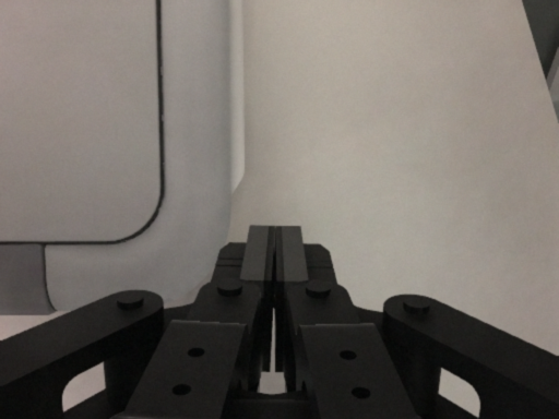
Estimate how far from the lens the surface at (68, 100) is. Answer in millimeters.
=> 185 mm
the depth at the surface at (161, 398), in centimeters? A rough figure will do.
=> 8 cm
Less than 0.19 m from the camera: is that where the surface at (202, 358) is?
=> Yep
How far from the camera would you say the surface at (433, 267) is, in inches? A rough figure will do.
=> 21 in
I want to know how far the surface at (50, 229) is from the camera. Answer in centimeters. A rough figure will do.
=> 19 cm
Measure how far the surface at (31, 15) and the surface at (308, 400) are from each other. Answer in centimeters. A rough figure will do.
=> 15 cm
